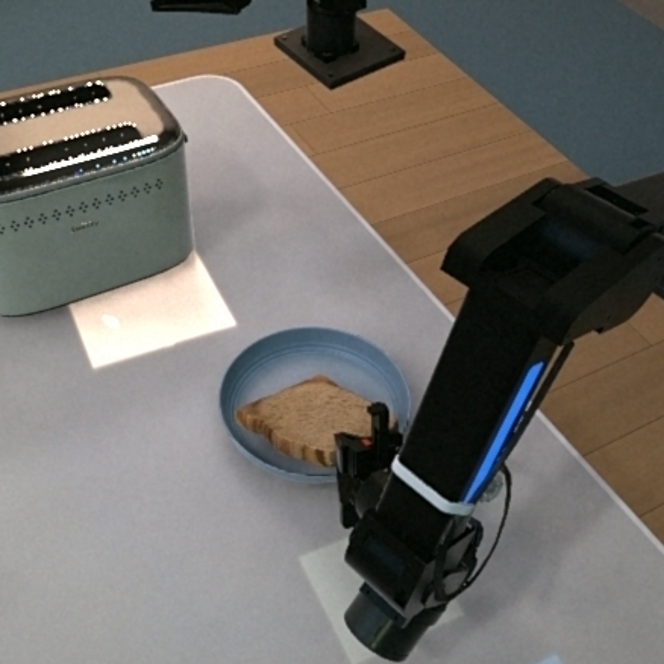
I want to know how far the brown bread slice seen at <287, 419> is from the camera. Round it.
approx. 82 centimeters
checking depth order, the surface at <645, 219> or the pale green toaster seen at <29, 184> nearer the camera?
the surface at <645, 219>
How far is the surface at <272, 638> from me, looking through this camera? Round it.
approx. 73 centimeters
